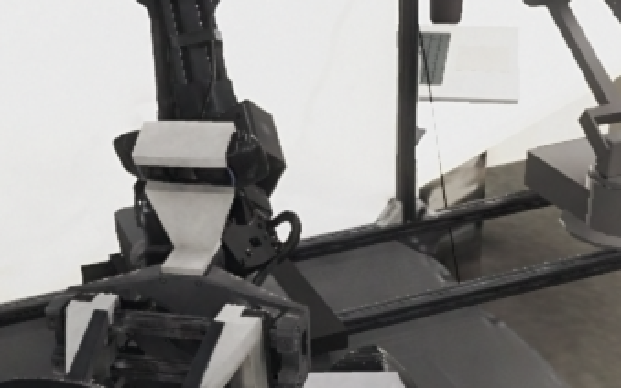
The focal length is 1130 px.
Distance between the surface at x=587, y=229 and the surface at x=533, y=11 please
Use feet.
3.3 feet
Distance between the surface at x=244, y=354 and the surface at x=413, y=96 please
Use feet.
2.6 feet
Distance between the surface at x=495, y=13 and the surface at x=284, y=323 please
Use feet.
5.9 feet
Estimate the distance from the camera to the surface at x=389, y=211. Use feet.
4.7 feet
Determine whether the surface at x=587, y=229 is located at a distance greater than 3 feet from the camera. Write 1 for yes and 0 for no.
1
